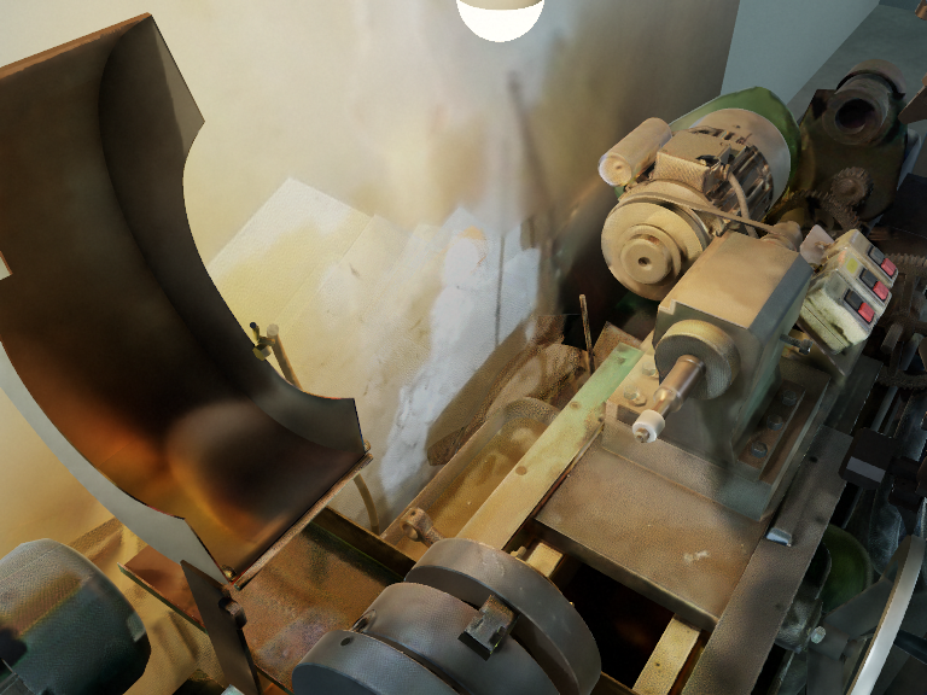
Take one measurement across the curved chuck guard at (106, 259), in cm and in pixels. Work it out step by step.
Real size: about 37.9 cm
Opposite edges: (4, 65), (267, 564)
Apparent size = sqrt((267 - 4)^2 + (564 - 65)^2) = 564 px
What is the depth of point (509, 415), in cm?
133.1
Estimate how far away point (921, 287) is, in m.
1.479
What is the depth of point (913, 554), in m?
0.833
